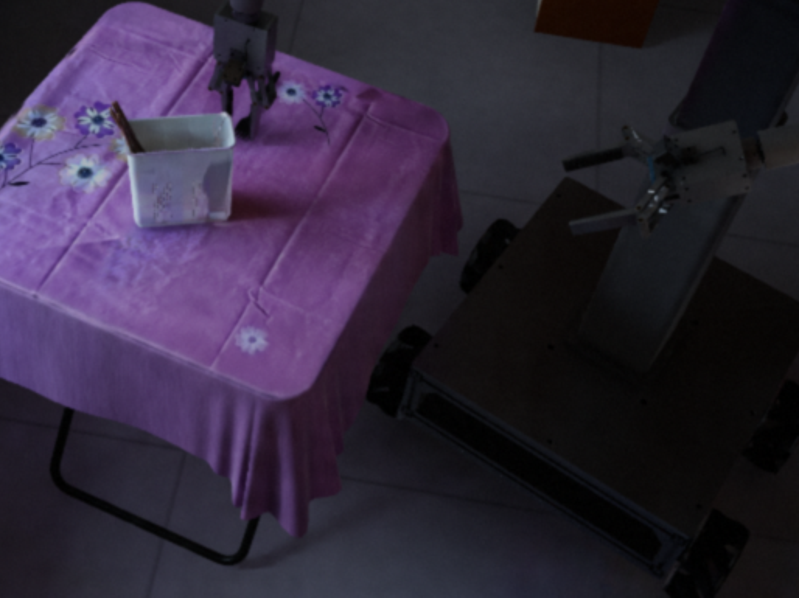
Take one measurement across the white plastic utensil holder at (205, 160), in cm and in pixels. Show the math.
Physical size ≈ 14.3 cm
Edges: (129, 173), (233, 166)
Size in the image = √((233 - 129)² + (173 - 166)²) = 104 px
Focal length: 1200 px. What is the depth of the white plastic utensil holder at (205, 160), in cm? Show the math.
Depth = focal length · physical size / size in the image = 1200 · 14.3 / 104 = 165.0 cm
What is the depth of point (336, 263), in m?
1.732
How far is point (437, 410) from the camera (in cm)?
223.2
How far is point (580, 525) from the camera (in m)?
2.140
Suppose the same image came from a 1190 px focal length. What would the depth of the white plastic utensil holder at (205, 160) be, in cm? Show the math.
Depth = focal length · physical size / size in the image = 1190 · 14.3 / 104 = 163.6 cm
